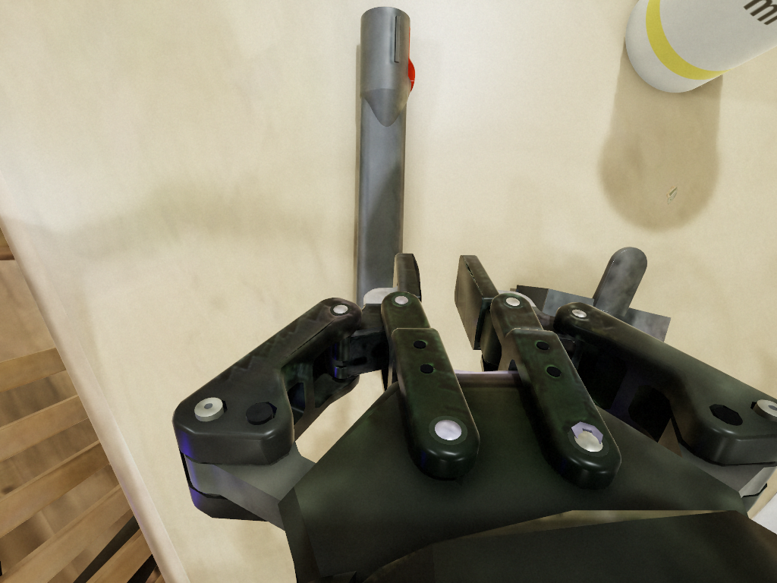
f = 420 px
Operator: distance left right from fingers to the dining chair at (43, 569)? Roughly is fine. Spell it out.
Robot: Left by twenty-six centimetres.
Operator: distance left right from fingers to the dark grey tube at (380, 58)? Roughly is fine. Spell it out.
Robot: Left by two centimetres.
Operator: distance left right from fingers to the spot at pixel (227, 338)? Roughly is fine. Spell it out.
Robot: Left by thirteen centimetres.
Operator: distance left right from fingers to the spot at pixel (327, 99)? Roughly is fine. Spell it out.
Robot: Left by six centimetres.
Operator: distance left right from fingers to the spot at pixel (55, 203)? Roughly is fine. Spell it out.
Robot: Left by twenty-five centimetres.
